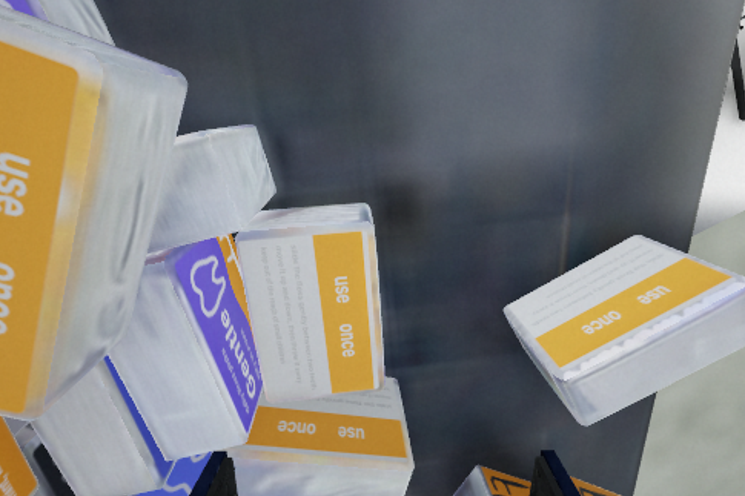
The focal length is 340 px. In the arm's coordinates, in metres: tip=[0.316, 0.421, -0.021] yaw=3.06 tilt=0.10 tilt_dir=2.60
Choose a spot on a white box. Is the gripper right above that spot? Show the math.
White box: pixel (294, 281)
Going straight down, the gripper lands at: (370, 356)
Error right in the image: about -0.032 m
Error up in the image: about 0.039 m
Image right, in the arm's axes = (cos(yaw), sin(yaw)) = (cos(3.06), sin(3.06)) = (-0.997, 0.082)
Image up, in the arm's axes = (-sin(yaw), cos(yaw)) = (-0.082, -0.997)
Move = error right * image right + error up * image up = -0.032 * (-0.997, 0.082) + 0.039 * (-0.082, -0.997) = (0.029, -0.042) m
Target = tip + move = (0.316, 0.421) + (0.029, -0.042) = (0.345, 0.379) m
Distance to move = sqrt(0.029^2 + (-0.042)^2) = 0.051 m
Lined up (within 0.02 m)? 0.051 >= 0.02, so no
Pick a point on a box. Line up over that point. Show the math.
Box: pixel (587, 318)
Going straight down, the gripper lands at: (370, 356)
Error right in the image: about 0.102 m
Error up in the image: about 0.014 m
Image right, in the arm's axes = (cos(yaw), sin(yaw)) = (cos(3.06), sin(3.06)) = (-0.997, 0.082)
Image up, in the arm's axes = (-sin(yaw), cos(yaw)) = (-0.082, -0.997)
Move = error right * image right + error up * image up = 0.102 * (-0.997, 0.082) + 0.014 * (-0.082, -0.997) = (-0.103, -0.006) m
Target = tip + move = (0.316, 0.421) + (-0.103, -0.006) = (0.213, 0.415) m
Distance to move = sqrt((-0.103)^2 + (-0.006)^2) = 0.103 m
Lined up before moving (within 0.02 m)? 0.103 >= 0.02, so no
